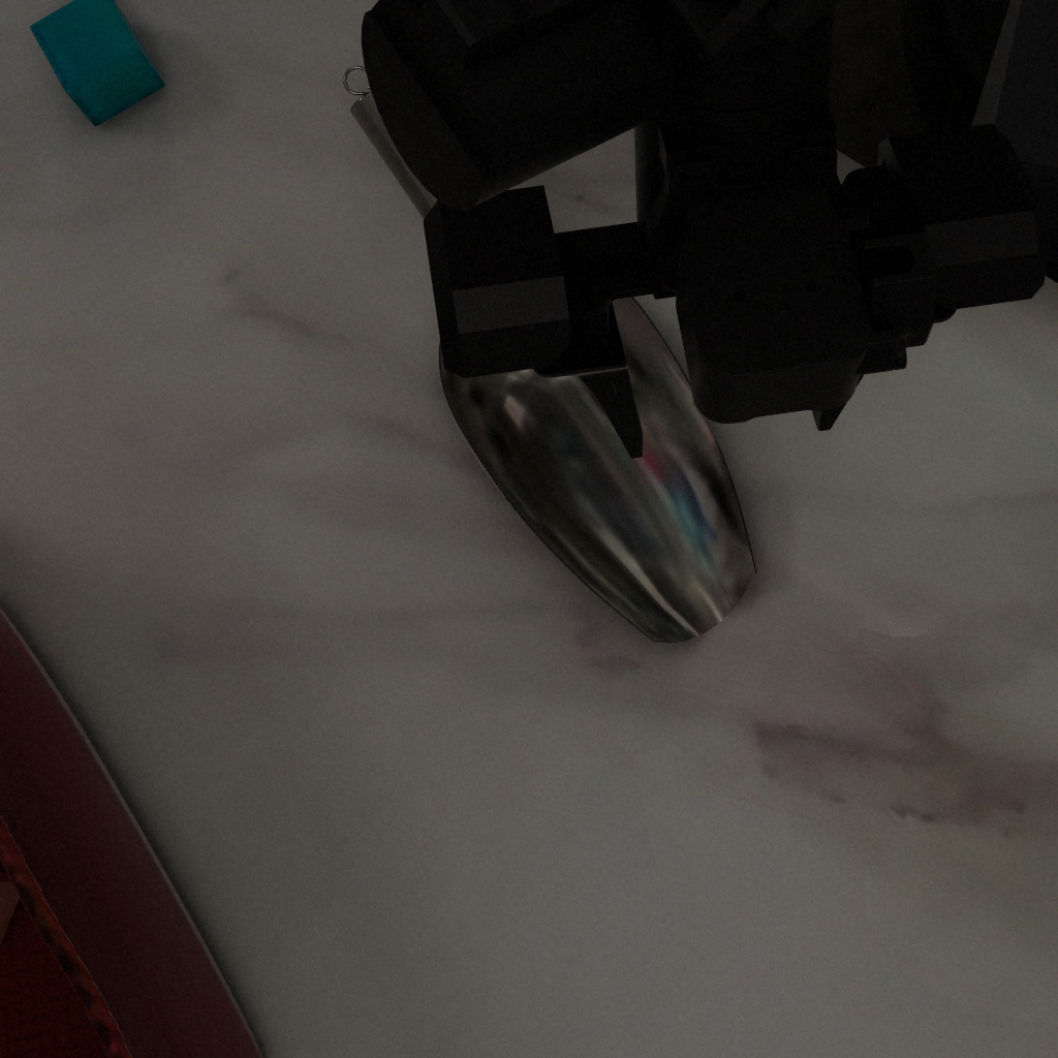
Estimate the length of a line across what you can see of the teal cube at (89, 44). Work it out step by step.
Physical span ≈ 5.6 cm
Endpoints: (66, 4), (127, 108)
Apparent span = √((127 - 66)² + (108 - 4)²) = 121 px
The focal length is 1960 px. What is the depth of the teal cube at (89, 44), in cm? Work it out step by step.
Depth = focal length · physical span / apparent span = 1960 · 5.6 / 121 = 90.7 cm
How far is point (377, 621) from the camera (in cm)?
88.4
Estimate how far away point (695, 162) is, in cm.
54.4
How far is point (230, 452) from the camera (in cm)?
90.6
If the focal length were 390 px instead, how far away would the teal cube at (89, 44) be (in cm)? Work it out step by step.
Depth = focal length · physical span / apparent span = 390 · 5.6 / 121 = 18.0 cm
